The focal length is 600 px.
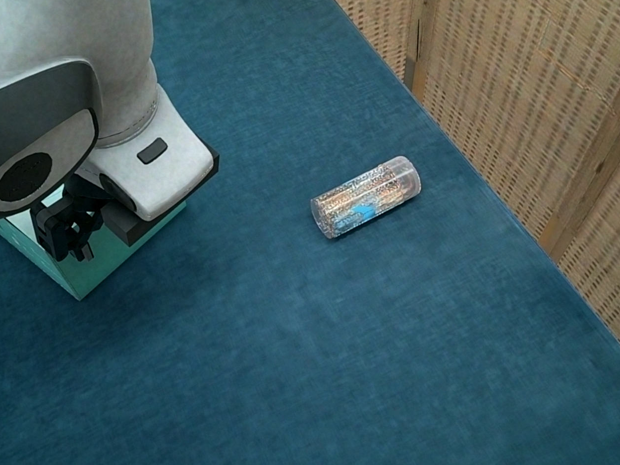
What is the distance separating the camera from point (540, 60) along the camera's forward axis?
3.505 ft

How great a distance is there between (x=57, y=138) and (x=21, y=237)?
1.115ft

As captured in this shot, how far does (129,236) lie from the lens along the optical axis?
0.414 meters

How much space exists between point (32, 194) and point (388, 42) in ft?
3.693

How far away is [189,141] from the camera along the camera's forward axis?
41.3 centimetres

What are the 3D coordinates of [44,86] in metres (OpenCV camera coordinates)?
(-0.128, -0.070, 0.290)

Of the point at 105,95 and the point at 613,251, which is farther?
the point at 613,251

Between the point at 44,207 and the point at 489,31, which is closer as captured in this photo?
the point at 44,207

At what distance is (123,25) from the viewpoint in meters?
0.315

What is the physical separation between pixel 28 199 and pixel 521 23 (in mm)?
981

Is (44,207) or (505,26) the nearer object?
(44,207)

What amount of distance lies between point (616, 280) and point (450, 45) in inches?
22.78

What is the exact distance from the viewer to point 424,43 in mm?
1352

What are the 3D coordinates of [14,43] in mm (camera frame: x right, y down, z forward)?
(-135, -86, 276)

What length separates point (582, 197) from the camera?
1131mm

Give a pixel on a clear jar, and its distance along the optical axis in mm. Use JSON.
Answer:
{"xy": [371, 202], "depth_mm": 648}

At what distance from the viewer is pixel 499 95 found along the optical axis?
1213 millimetres

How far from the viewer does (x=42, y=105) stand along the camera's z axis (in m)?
0.289
